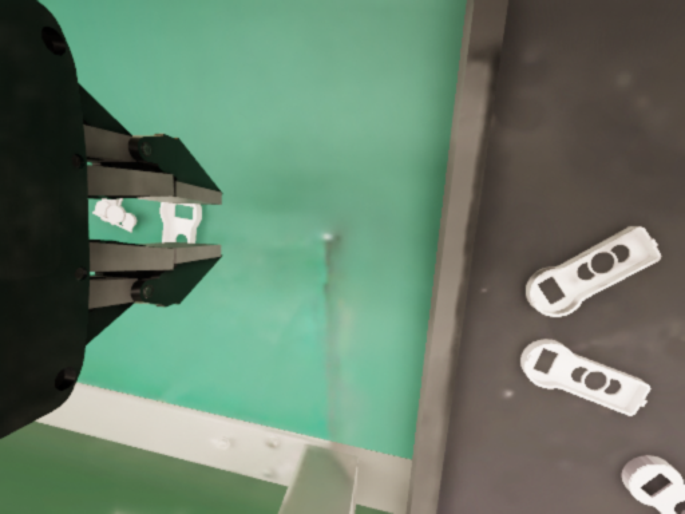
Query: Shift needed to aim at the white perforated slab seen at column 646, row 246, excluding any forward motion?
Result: Right by 8.5 inches; down by 0.4 inches.
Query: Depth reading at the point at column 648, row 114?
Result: 5.7 inches.
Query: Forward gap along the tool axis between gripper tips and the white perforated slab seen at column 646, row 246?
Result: 0.6 inches.
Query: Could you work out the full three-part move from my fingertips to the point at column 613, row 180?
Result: Right by 7.9 inches; up by 0.8 inches; forward by 0.6 inches.
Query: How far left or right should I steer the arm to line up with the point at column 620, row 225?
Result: Right by 8.1 inches.
